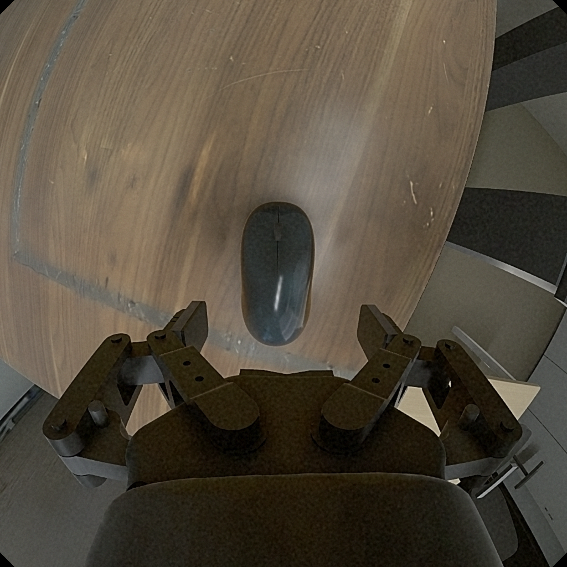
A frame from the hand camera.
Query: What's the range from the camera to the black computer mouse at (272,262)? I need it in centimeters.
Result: 19
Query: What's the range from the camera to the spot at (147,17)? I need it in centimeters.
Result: 14
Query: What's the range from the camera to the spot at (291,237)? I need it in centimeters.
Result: 19
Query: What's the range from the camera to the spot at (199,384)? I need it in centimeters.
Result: 7
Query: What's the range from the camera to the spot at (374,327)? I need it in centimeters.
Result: 12
